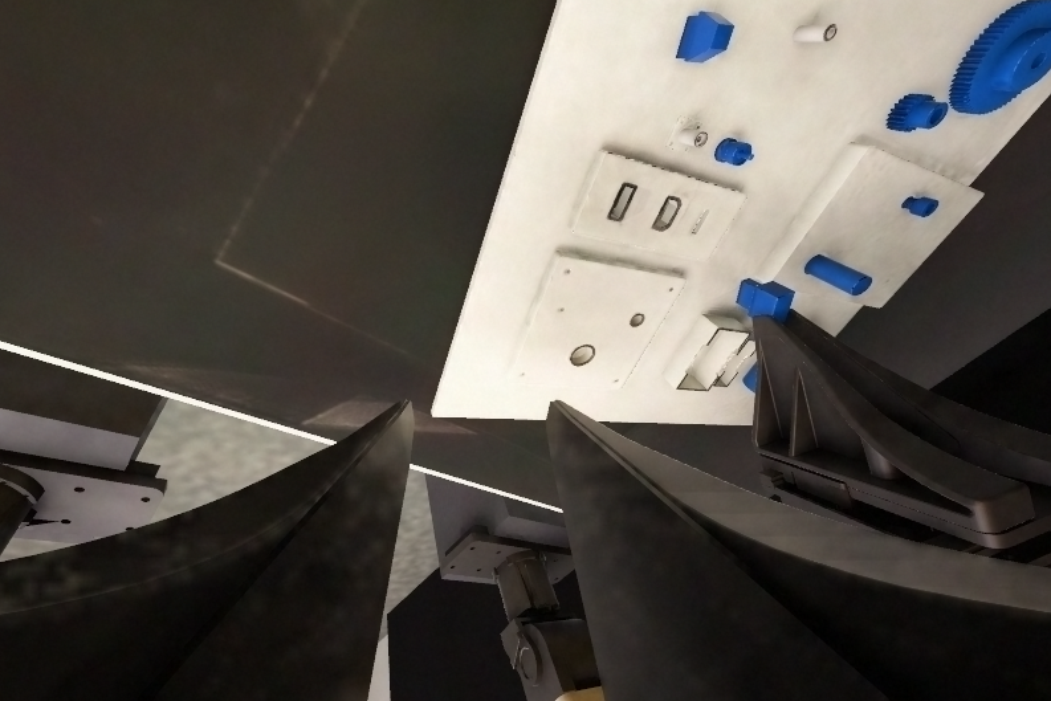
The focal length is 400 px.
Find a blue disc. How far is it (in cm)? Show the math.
Position in the image: (985, 82)
Edges: (983, 29), (1036, 82)
Apparent size = sqrt((1036 - 983)**2 + (82 - 29)**2) = 75 px
Actual size ~ 5.0 cm
Depth = focal length * actual size / apparent size = 400 * 5.0 / 75 = 26.7 cm
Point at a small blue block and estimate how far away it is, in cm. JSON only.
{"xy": [711, 33], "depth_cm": 19.4}
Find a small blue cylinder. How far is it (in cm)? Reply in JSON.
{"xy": [823, 264], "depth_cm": 30.1}
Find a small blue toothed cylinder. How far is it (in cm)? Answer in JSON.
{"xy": [921, 117], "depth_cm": 25.5}
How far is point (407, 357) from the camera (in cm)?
29.9
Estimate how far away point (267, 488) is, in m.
0.053
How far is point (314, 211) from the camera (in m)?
0.226
